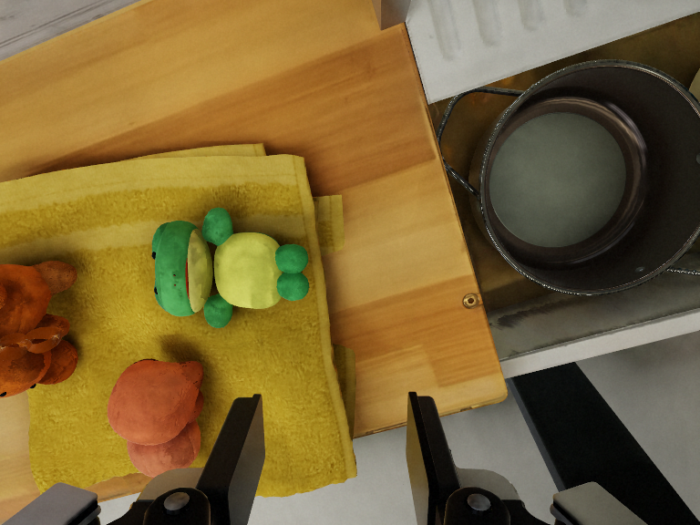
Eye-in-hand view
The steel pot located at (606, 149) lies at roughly 31 cm from the camera.
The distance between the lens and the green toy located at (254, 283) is 21 cm.
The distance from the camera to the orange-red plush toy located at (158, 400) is 21 cm.
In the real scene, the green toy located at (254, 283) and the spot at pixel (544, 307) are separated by 20 cm, point to point.
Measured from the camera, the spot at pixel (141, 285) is 24 cm away.
